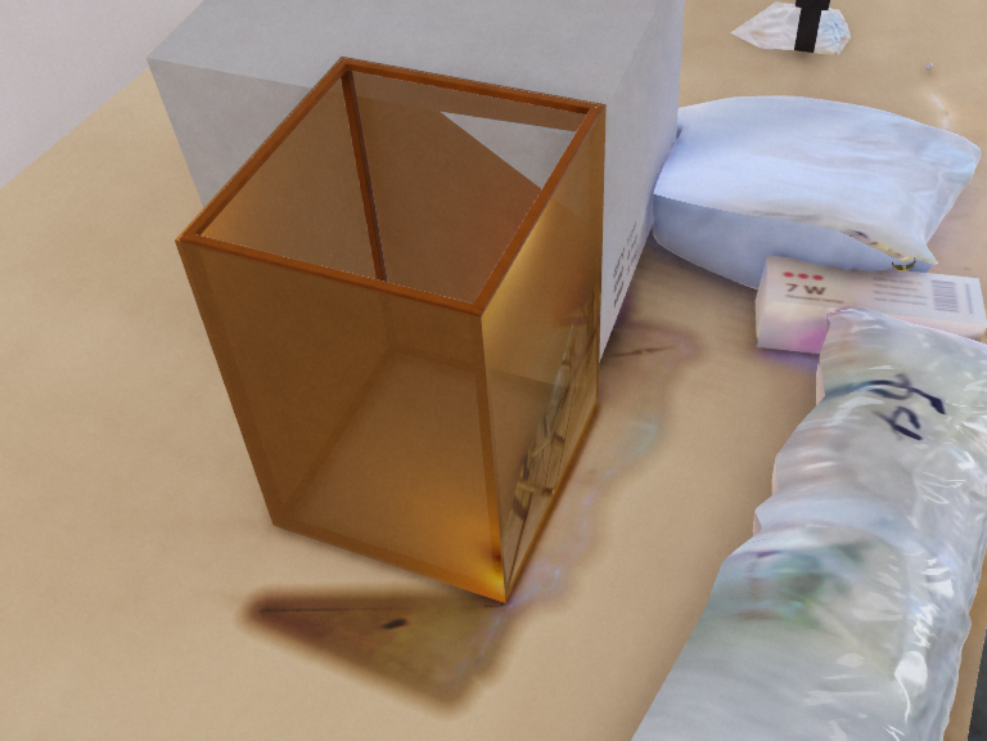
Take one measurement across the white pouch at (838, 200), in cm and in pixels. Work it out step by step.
Actual size ≈ 17.3 cm
Edges: (659, 175), (944, 216)
Apparent size = sqrt((944 - 659)^2 + (216 - 175)^2) = 288 px
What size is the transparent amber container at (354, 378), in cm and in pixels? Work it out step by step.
Actual size ≈ 24.2 cm
Edges: (345, 549), (431, 72)
Apparent size = sqrt((431 - 345)^2 + (549 - 72)^2) = 485 px
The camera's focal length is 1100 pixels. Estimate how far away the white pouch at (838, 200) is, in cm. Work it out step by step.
Depth = focal length * actual size / apparent size = 1100 * 17.3 / 288 = 66.1 cm
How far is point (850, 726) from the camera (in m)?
0.442
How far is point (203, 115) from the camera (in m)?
0.615
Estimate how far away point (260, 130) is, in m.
0.604
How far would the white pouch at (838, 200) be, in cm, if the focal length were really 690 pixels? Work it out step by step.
Depth = focal length * actual size / apparent size = 690 * 17.3 / 288 = 41.4 cm
